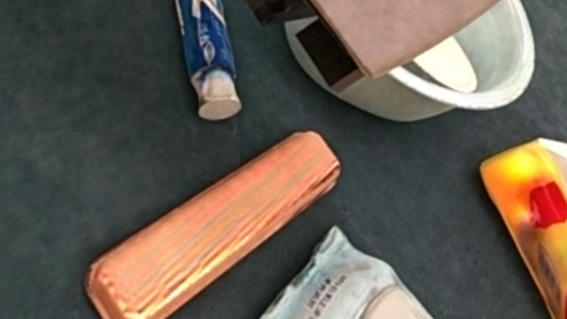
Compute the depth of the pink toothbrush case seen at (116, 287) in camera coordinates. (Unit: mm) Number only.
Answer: 282
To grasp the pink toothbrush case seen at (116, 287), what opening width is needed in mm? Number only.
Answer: 51
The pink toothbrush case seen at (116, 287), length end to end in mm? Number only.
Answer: 193
